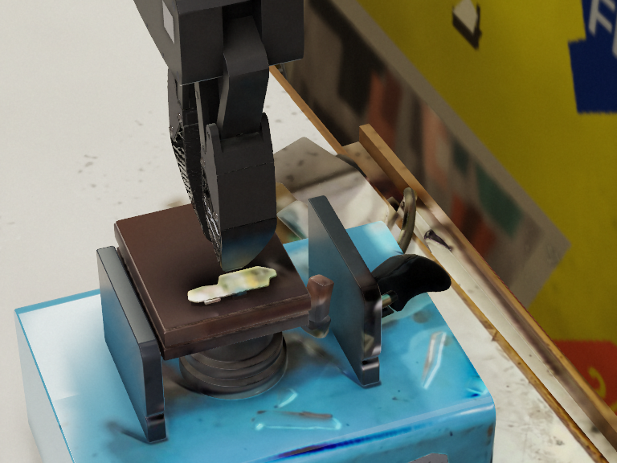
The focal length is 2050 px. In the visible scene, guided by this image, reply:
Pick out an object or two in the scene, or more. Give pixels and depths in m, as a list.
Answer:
- pale yellow circuit board (239,280): 0.981 m

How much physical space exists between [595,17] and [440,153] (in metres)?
0.375

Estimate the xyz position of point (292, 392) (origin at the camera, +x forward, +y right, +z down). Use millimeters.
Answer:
(1029, -8, 81)

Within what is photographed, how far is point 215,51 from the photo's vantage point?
84.4 centimetres

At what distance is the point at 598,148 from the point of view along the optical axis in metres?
1.716

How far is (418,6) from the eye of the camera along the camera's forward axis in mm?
1971

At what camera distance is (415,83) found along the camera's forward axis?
79.66 inches

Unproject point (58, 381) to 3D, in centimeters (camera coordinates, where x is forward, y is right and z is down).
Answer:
(103.7, -12.6, 7.6)

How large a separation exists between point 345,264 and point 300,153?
0.323 m

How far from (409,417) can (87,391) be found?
0.162 meters

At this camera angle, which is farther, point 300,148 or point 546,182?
point 546,182

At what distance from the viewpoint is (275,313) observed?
982 millimetres

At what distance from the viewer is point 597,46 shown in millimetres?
1674

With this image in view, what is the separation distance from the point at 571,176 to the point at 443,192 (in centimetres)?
27.4

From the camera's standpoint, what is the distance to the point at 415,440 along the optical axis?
101.6 centimetres

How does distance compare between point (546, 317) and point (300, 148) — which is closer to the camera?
point (300, 148)

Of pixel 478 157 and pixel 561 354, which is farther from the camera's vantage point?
pixel 478 157

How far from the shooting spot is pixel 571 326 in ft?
6.064
